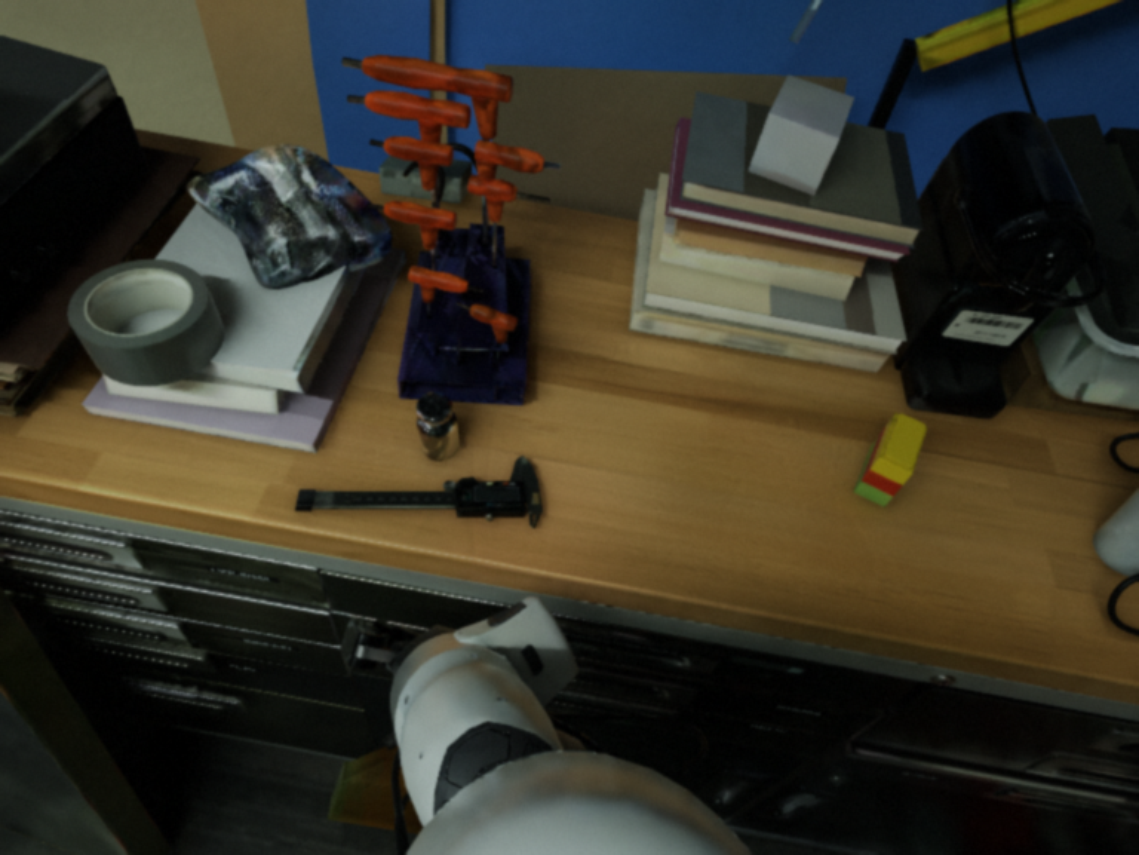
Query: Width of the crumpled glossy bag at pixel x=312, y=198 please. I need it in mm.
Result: Best guess: 118 millimeters.
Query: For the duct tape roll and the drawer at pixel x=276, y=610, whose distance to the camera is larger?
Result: I think the drawer.
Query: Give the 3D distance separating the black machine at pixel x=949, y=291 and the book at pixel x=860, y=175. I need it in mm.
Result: It's about 149 millimeters.
